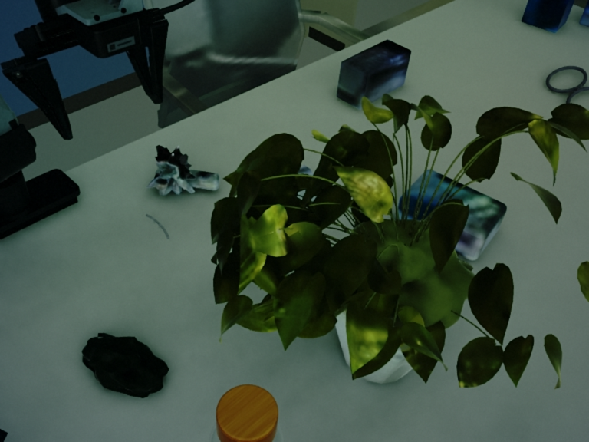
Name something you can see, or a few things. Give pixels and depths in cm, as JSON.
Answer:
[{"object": "dark box", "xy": [390, 64], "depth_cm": 120.2}, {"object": "potted green plant", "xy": [405, 265], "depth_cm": 63.3}]

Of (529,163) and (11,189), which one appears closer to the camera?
(11,189)

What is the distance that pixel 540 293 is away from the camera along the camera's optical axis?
2.926 ft

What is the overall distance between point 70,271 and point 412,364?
501mm

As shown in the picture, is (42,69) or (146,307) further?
(146,307)

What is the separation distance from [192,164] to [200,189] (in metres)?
0.07

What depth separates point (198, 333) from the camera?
798mm

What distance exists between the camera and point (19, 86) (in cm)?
56.3

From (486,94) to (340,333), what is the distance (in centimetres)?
75.8

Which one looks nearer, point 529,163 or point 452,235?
point 452,235

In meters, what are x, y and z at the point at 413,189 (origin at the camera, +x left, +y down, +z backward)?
(-0.186, -0.049, -0.960)

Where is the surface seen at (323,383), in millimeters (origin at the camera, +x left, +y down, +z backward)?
(-35, 200, -757)

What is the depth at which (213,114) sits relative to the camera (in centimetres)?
116.4

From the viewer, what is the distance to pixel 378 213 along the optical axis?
22.80 inches

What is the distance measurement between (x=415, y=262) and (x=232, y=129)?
584 millimetres

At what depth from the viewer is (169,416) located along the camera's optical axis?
711 mm

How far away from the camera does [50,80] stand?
0.54 metres

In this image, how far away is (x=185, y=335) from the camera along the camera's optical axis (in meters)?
0.79
